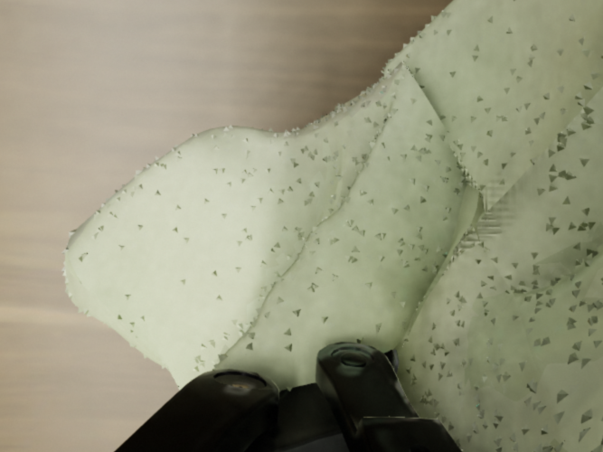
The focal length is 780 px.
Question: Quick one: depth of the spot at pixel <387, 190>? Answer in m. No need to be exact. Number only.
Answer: 0.14

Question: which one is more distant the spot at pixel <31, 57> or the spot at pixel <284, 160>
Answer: spot at pixel <31, 57>

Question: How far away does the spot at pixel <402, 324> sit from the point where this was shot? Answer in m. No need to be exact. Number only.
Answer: 0.14

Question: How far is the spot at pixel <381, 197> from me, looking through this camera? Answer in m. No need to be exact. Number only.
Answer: 0.14

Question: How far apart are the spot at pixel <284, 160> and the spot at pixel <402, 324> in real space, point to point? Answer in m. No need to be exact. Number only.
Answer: 0.05

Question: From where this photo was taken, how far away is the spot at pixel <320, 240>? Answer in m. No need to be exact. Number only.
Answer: 0.14

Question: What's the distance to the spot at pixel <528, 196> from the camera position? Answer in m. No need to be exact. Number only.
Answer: 0.13

